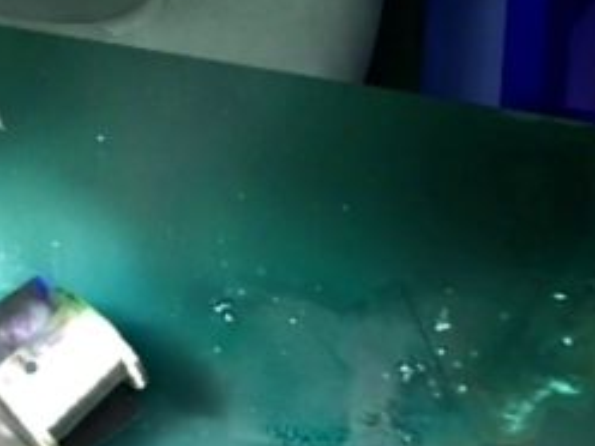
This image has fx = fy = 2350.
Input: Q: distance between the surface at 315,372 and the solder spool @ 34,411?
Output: 15.0 centimetres
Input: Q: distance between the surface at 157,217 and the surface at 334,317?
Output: 9.6 centimetres
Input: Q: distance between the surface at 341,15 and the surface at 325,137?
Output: 52.4 centimetres
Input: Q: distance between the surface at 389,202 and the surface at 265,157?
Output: 6.4 centimetres
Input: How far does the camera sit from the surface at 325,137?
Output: Around 113.4 centimetres.
